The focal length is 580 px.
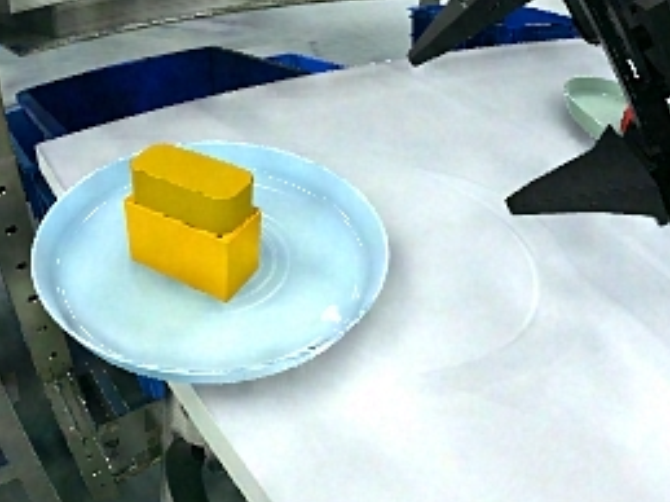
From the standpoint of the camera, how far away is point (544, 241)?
361 millimetres

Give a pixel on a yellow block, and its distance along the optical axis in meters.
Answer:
(216, 234), 0.254 meters

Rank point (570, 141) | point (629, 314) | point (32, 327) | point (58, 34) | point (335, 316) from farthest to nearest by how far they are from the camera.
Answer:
point (32, 327), point (570, 141), point (58, 34), point (629, 314), point (335, 316)

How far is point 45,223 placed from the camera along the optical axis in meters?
0.28

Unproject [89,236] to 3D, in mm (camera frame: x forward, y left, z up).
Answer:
(302, 136, 9)

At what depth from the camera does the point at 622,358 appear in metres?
0.29

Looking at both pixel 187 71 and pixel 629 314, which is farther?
pixel 187 71

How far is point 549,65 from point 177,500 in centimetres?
63.8

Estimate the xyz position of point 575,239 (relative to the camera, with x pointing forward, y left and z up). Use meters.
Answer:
(0.369, -0.162, 0.010)

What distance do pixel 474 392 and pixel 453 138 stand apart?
0.831ft

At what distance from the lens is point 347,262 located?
0.31 meters

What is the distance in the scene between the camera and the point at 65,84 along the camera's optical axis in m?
0.82

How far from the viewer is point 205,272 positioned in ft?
0.88

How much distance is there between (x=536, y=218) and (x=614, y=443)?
0.580 ft

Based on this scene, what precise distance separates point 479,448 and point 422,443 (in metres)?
0.03

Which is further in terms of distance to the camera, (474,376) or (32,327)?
(32,327)

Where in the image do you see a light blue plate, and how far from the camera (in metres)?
(345, 247), 0.321 metres

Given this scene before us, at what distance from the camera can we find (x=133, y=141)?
402mm

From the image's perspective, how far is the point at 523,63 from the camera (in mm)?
647
